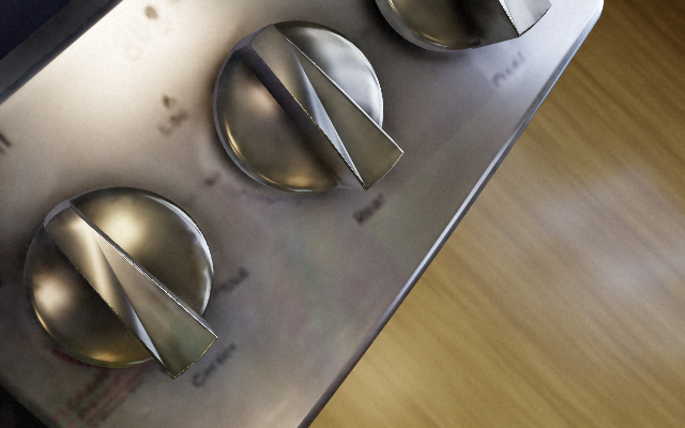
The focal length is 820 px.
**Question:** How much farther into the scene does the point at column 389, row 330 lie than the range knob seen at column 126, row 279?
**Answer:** About 95.2 cm.

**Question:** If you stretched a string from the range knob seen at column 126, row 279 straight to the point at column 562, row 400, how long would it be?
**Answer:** Around 105.4 cm, point to point.

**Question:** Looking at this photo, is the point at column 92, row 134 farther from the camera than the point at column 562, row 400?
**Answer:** No.

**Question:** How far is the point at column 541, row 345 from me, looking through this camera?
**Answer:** About 117.6 cm.

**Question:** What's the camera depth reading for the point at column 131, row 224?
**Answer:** About 22.6 cm.

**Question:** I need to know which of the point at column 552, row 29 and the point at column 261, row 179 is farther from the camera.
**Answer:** The point at column 552, row 29, it's more distant.

